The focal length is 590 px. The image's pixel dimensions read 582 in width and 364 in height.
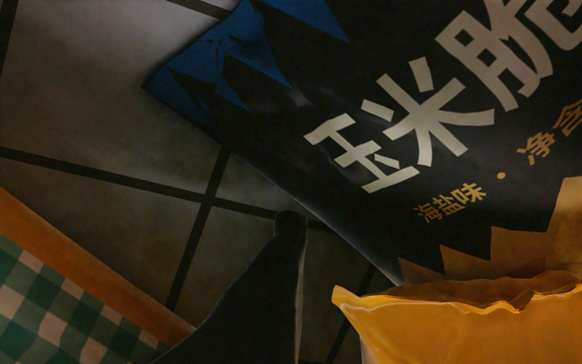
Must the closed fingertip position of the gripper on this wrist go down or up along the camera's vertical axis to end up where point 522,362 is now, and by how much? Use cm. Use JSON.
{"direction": "down", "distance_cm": 1.9}

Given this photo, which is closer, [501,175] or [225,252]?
[501,175]

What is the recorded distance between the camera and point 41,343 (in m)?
0.088

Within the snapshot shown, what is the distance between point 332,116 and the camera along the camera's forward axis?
11.6 centimetres

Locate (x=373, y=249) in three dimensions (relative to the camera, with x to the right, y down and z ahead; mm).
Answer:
(19, 15, 134)

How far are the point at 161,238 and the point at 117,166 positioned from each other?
20 mm

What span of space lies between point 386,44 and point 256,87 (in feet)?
0.093

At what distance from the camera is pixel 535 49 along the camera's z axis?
99 millimetres

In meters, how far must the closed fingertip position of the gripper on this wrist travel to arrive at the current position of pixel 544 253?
0.013

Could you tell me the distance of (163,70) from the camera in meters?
0.119

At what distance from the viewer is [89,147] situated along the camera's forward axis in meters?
0.123

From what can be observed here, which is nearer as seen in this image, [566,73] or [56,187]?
[566,73]

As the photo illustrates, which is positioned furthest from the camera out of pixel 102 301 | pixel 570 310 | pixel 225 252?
pixel 225 252

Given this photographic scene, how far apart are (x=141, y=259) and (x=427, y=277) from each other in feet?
0.217

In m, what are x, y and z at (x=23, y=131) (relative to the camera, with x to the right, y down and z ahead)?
(-0.053, -0.010, 0.118)

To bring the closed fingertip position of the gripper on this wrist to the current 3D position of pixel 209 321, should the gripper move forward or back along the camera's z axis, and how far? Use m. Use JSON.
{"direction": "back", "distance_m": 0.045}

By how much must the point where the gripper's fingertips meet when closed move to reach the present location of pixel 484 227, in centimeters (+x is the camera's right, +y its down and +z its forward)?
(-0.3, -0.6, 0.1)

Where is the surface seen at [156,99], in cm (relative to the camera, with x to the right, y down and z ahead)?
(-2.8, -1.7, 12.3)

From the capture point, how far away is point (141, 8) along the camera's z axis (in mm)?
115

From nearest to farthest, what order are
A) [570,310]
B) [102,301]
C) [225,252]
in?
[102,301]
[570,310]
[225,252]

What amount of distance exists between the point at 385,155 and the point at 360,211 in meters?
0.015

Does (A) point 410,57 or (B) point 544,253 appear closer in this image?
(A) point 410,57

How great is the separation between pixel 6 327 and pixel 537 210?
9.8cm

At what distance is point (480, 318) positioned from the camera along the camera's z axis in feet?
0.382

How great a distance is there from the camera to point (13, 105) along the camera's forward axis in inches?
4.56

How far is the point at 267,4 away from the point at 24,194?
2.50 inches

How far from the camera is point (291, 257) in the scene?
0.098m
